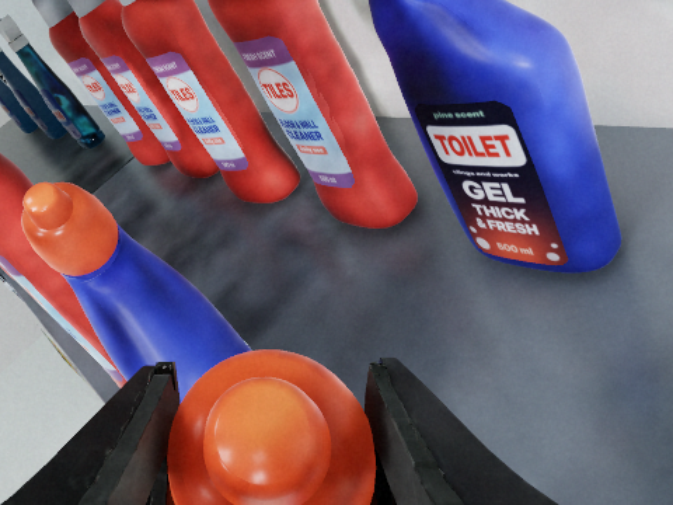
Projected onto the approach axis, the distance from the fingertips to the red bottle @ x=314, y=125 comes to 13.4 inches.
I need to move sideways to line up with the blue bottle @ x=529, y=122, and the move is 4.8 inches to the right.
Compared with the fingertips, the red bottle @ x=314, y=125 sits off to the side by 1.3 inches to the right.
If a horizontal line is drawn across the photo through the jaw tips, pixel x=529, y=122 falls above it.
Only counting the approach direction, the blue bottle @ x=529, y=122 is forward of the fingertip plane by 8.2 inches.
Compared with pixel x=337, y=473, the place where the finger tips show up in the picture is higher.
